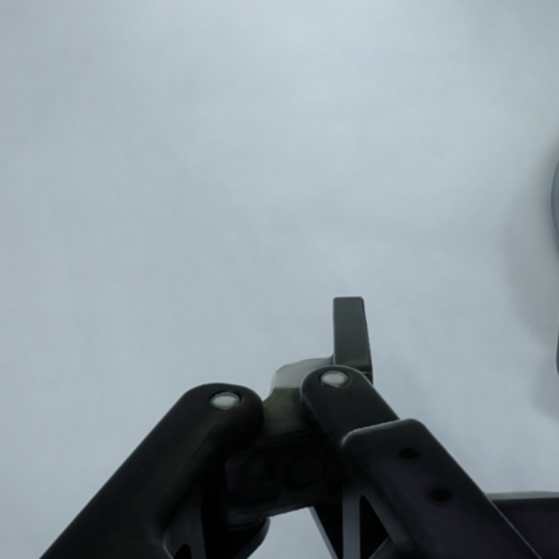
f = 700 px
Prompt: If you measured straight from the spot at pixel (464, 443) to the spot at pixel (298, 379) with a ruler, what would you get in meters?
Response: 0.183 m

Prompt: Would the spot at pixel (72, 259) be more than 0.1 m from the camera in this shot?
Response: Yes

Prompt: How long would a straight line from the spot at pixel (446, 155) to the spot at pixel (72, 259) be in meters?
Response: 0.162 m

Prompt: Give me the depth of the spot at pixel (298, 379). (Unit: meters)
Response: 0.132 m

Prompt: Depth to the spot at pixel (279, 105), please. (Unit: meters)
Response: 0.293 m

